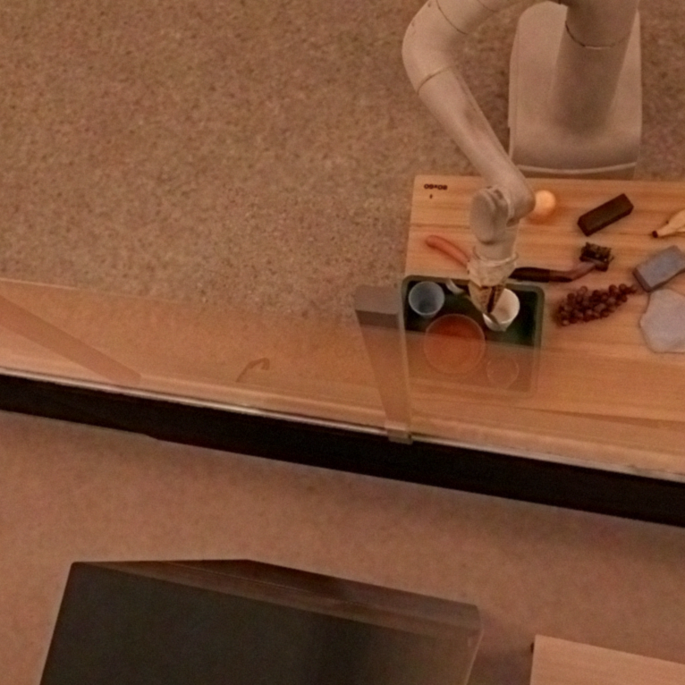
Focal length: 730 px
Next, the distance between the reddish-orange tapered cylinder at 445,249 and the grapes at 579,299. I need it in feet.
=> 1
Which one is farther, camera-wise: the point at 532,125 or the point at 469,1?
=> point at 532,125
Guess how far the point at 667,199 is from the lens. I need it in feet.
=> 6
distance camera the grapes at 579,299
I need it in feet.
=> 6
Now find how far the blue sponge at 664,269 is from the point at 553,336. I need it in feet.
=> 1
